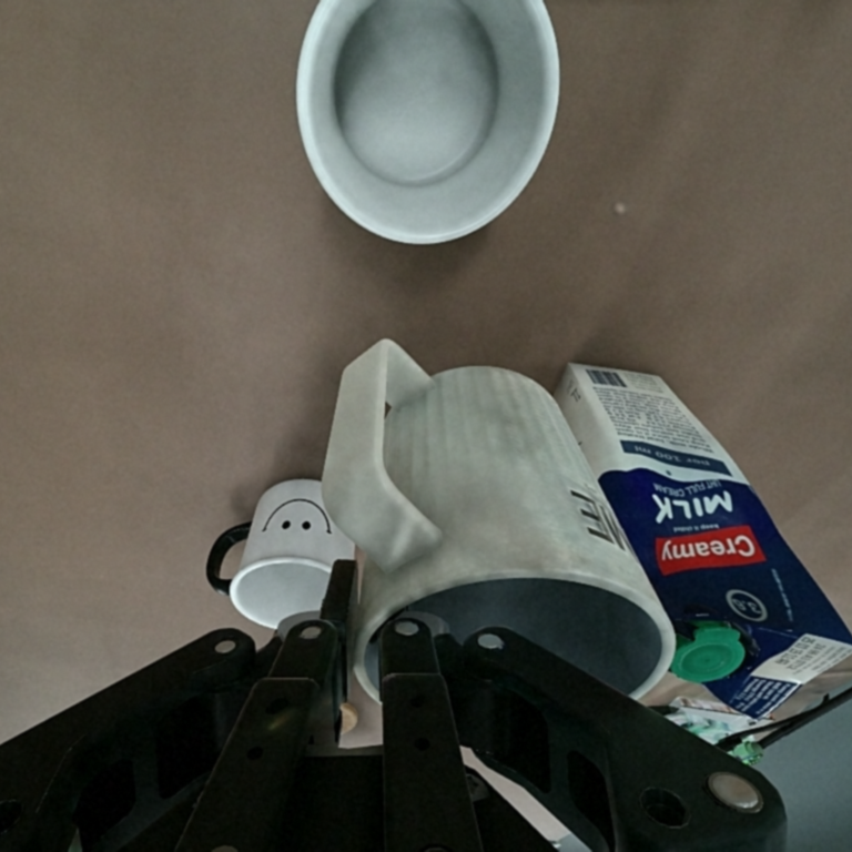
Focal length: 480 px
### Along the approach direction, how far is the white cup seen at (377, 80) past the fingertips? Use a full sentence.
In the pointing direction, the distance still to close between the jaws and the white cup seen at (377, 80) is 11.9 cm.

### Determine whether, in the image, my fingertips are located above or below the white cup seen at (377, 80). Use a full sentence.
In the image, the fingertips are below the white cup seen at (377, 80).

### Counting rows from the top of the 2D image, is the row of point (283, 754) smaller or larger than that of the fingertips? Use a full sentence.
The row number is larger for point (283, 754).

